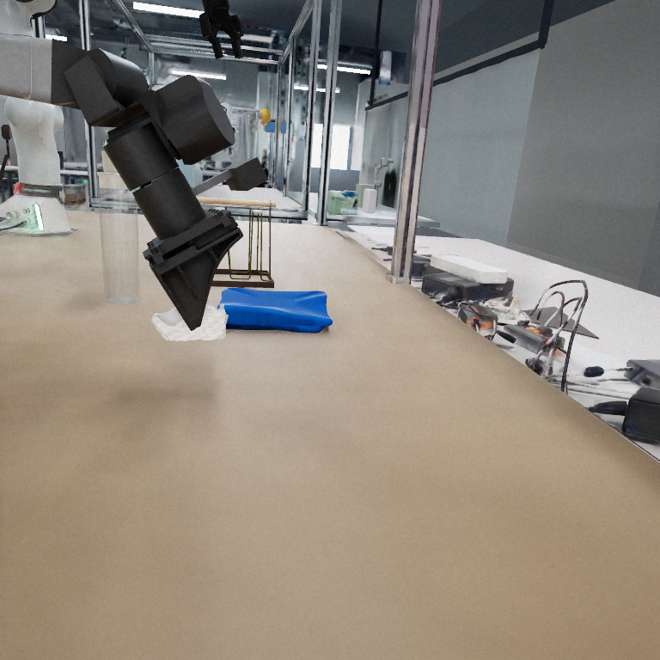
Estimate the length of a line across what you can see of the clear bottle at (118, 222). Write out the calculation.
True size ≈ 21.5 cm
Opposite edges: (116, 174), (123, 305)
Size in pixels = √((123 - 116)² + (305 - 174)²) = 131 px
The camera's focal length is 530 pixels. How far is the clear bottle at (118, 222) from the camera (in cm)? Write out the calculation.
Distance = focal length × true size / size in pixels = 530 × 21.5 / 131 = 87.0 cm
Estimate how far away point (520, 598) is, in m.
0.338
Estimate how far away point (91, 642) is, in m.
0.284
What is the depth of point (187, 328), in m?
0.584
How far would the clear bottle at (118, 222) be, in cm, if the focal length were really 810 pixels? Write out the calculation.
Distance = focal length × true size / size in pixels = 810 × 21.5 / 131 = 132.9 cm
